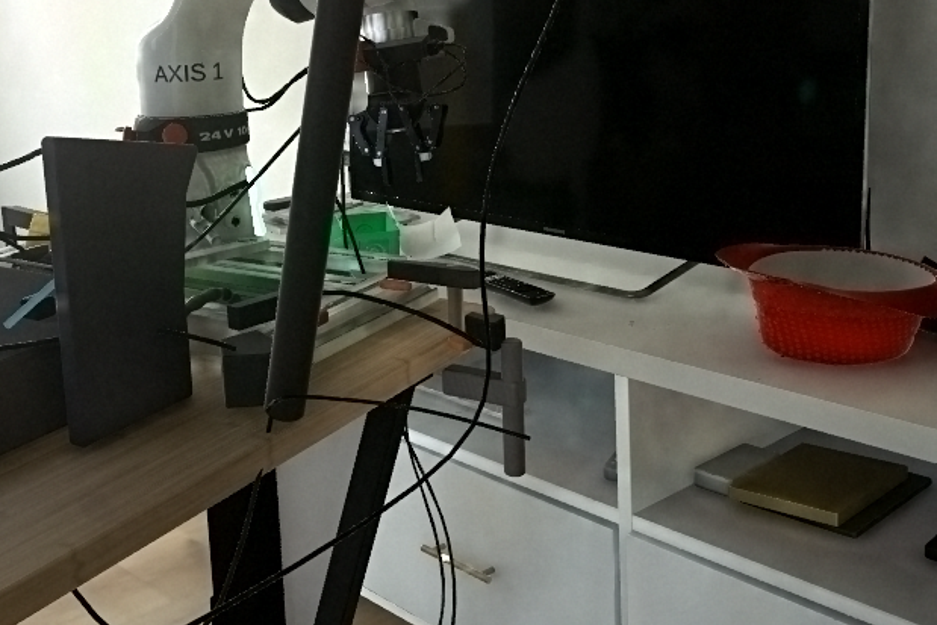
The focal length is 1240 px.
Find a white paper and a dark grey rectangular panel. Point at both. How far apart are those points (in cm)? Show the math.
White paper: pixel (415, 238), depth ≈ 194.3 cm
Dark grey rectangular panel: pixel (133, 220), depth ≈ 96.8 cm
Gap across the image ≈ 27.5 cm
Depth gap = 194.3 - 96.8 = 97.5 cm
Distance = sqrt(gap across the image^2 + depth gap^2) = sqrt(27.5^2 + 97.5^2) = 101.3 cm
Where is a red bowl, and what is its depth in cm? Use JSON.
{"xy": [818, 291], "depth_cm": 125.6}
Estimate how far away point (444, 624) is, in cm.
175.5
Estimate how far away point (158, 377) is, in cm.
100.3
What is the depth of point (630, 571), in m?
1.454
